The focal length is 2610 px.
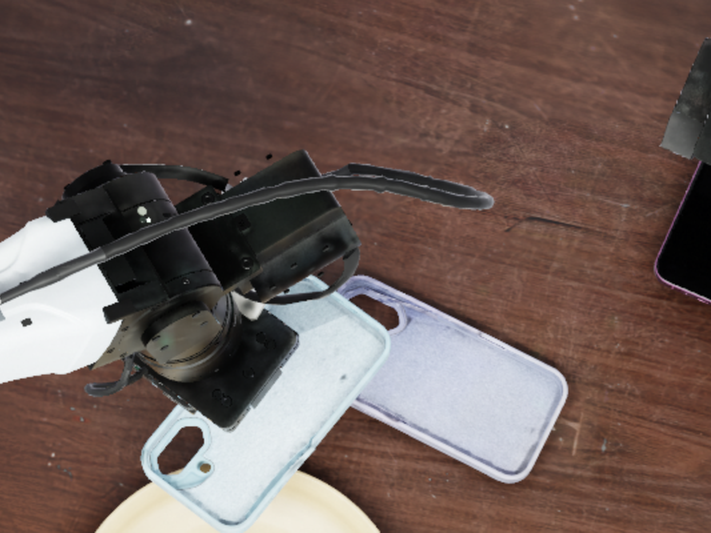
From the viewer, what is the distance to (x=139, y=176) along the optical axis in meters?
1.233

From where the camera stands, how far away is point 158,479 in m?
1.462

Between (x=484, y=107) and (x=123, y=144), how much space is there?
22.6 cm

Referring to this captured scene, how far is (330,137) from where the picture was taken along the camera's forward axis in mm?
1620

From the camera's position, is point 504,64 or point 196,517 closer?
point 196,517

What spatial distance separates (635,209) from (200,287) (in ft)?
1.545

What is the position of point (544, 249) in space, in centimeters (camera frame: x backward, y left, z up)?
(-160.3, -11.6, 1.0)

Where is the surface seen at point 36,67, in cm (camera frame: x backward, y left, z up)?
(-162.4, 19.8, 12.4)

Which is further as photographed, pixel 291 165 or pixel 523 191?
pixel 523 191

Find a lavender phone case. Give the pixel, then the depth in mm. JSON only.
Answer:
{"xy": [424, 372], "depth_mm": 1568}

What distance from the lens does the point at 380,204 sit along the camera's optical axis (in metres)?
1.607

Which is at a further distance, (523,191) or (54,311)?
(523,191)

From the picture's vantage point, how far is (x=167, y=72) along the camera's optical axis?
1.628 m

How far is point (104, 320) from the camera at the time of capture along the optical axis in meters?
1.190

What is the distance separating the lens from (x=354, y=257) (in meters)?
1.313

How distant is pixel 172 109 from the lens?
5.315 feet

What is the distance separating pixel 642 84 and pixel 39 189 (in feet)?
1.254

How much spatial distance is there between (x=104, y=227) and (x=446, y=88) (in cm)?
46.8
